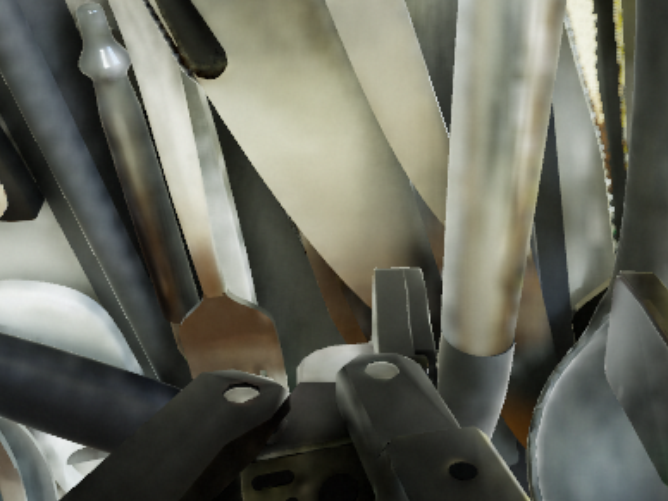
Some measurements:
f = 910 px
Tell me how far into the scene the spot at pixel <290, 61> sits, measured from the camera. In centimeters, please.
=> 19.7 centimeters
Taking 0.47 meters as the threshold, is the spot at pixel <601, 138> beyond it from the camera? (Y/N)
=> N
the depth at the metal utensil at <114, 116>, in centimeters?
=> 21.4 centimeters
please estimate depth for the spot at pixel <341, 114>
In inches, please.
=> 8.1 inches
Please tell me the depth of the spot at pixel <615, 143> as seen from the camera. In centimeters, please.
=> 22.5 centimeters
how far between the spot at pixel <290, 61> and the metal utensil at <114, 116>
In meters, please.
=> 0.046 meters
